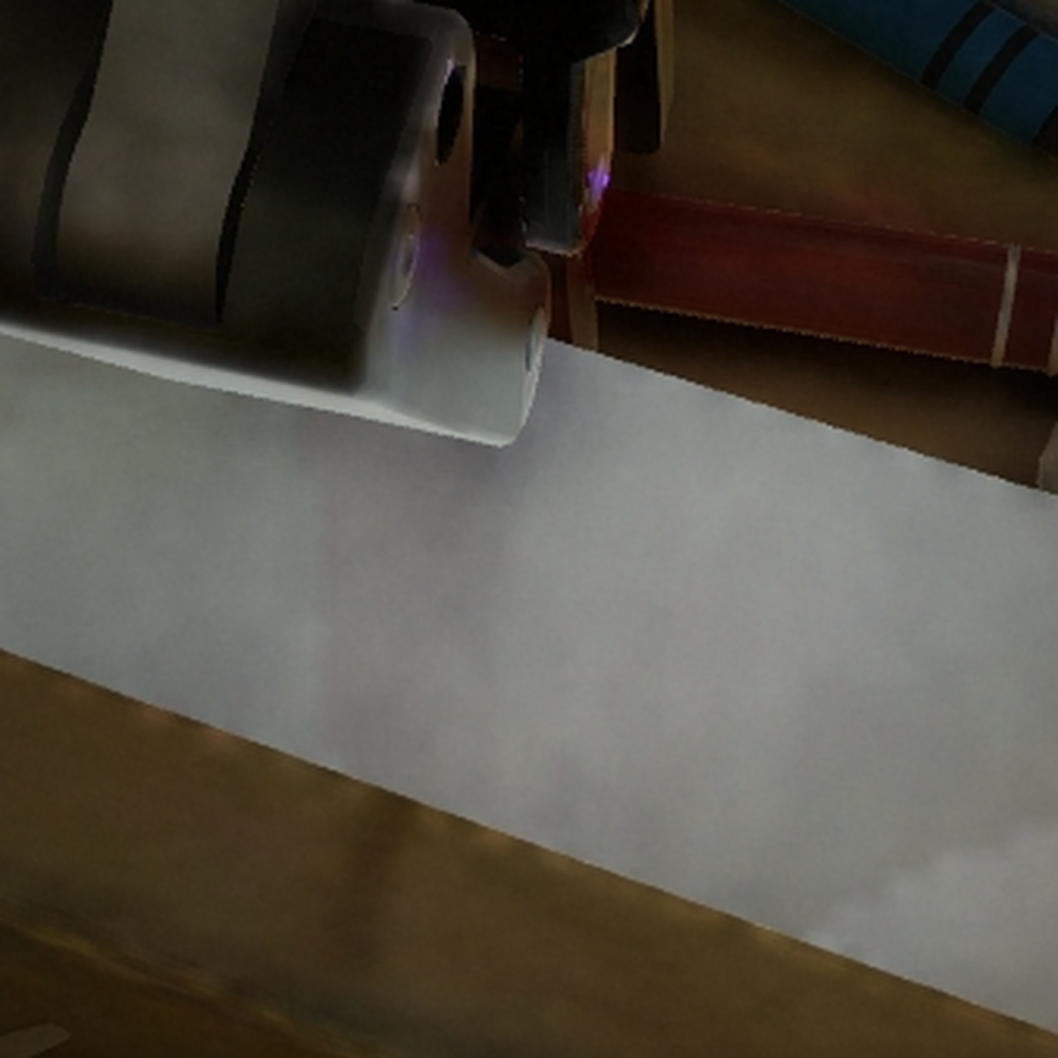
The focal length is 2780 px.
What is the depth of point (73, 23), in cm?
15.3
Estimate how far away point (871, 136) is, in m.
0.274
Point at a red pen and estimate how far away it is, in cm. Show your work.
Position in the image: (978, 317)
Opposite edges: (1021, 368), (1037, 251)
Apparent span = √((1037 - 1021)² + (368 - 251)²) = 118 px
True span ≈ 1.1 cm
Distance from the camera = focal length · true span / apparent span = 2780 · 1.1 / 118 = 25.9 cm
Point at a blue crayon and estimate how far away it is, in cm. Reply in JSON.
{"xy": [971, 35], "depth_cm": 27.1}
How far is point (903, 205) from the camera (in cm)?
26.9
